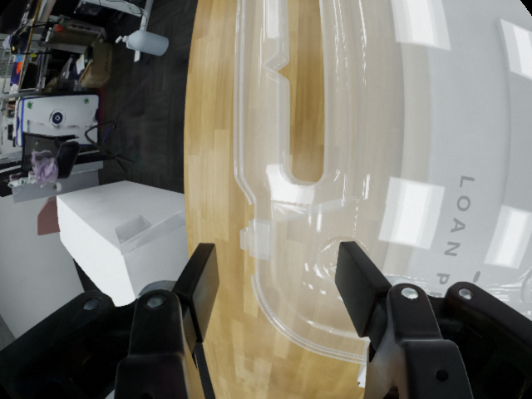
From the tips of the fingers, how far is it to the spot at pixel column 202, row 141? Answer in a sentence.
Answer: Measured from the fingertips, the spot at pixel column 202, row 141 is 260 mm away.
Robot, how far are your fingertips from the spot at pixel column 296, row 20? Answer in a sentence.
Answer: The spot at pixel column 296, row 20 lies roughly 270 mm from the fingertips.
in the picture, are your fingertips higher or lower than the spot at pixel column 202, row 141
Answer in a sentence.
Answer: The fingertips are lower in the picture.
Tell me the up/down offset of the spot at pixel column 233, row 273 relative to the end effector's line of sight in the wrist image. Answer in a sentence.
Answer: The tool-frame vertical offset from the gripper line to the spot at pixel column 233, row 273 comes out to 144 mm down.
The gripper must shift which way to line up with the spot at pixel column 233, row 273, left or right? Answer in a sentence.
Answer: To reach the spot at pixel column 233, row 273, the hand has to go left.
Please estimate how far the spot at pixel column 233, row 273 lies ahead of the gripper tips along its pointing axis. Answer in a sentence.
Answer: Only counting the approach direction, the spot at pixel column 233, row 273 is forward of the fingertip plane by 212 mm.
